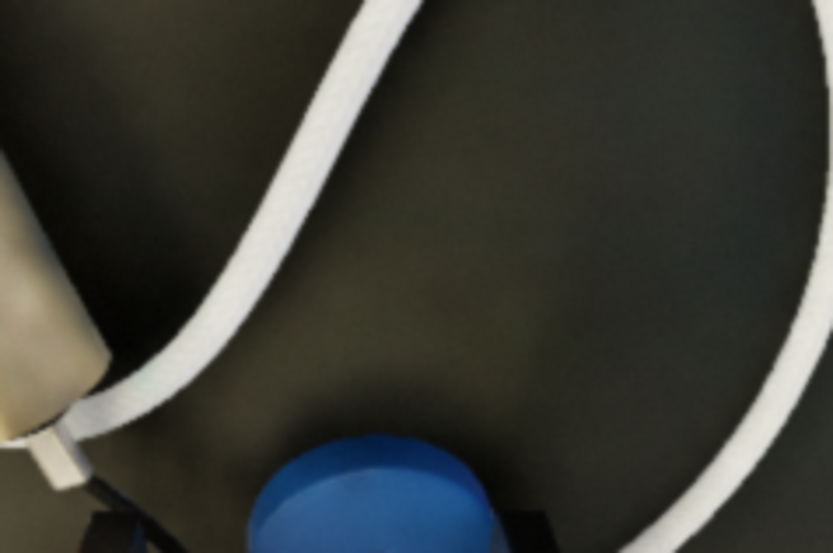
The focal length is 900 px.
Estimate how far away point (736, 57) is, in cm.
10.1
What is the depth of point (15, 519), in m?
0.132
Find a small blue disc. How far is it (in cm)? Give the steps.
Location: (425, 519)
Edge pixels: (249, 546), (489, 546)
Size in the image = 489 - 249 = 240 px
True size ≈ 3.3 cm
Depth = focal length · true size / size in the image = 900 · 3.3 / 240 = 12.4 cm
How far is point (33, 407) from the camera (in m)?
0.098
